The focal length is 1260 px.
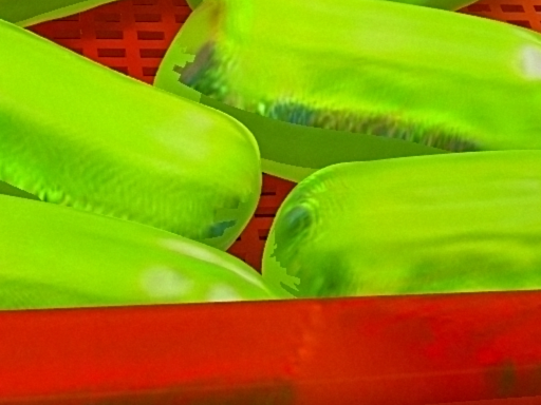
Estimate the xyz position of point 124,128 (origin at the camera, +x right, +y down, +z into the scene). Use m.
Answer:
(-0.032, -0.016, 0.279)

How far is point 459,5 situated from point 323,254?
0.13m

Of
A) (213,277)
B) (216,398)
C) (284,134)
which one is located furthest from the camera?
(284,134)

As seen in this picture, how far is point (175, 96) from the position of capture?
0.29 metres

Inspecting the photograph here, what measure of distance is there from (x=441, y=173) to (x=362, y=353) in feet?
0.35

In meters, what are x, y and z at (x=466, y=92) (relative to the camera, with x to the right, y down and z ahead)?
(0.048, -0.027, 0.303)

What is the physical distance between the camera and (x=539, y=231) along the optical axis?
276 mm

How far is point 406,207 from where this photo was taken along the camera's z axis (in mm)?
271

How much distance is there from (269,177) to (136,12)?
0.230 feet

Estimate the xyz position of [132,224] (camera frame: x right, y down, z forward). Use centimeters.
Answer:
(-2.8, 0.4, 26.1)

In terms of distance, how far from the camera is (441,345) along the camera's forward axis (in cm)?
18.4

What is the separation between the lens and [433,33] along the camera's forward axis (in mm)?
307

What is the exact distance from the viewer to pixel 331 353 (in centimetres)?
18.0

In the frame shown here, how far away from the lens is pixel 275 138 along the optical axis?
308 mm

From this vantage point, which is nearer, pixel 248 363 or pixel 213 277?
pixel 248 363

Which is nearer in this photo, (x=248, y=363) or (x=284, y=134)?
(x=248, y=363)

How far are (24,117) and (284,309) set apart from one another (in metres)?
0.11

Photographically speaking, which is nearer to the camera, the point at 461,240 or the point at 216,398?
the point at 216,398

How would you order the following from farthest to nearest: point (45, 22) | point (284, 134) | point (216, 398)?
point (45, 22)
point (284, 134)
point (216, 398)

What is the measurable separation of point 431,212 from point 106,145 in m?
0.07

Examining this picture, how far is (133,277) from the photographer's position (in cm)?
24.8

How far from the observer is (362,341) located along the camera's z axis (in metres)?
0.18

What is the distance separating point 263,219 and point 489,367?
146 millimetres
